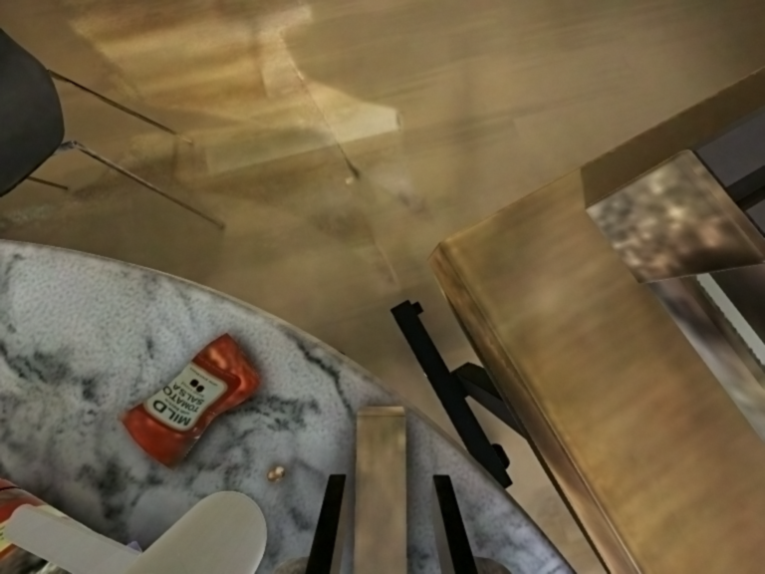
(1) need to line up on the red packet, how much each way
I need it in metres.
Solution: Left: 0.110 metres, up: 0.021 metres
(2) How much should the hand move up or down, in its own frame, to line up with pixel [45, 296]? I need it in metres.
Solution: Up: 0.073 metres
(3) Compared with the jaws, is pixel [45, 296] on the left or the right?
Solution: Left
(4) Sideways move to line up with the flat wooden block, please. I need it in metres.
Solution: Left: 0.003 metres
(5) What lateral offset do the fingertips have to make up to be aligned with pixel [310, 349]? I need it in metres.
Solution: Left: 0.046 metres
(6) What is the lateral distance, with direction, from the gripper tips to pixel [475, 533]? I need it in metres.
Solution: Right: 0.047 metres
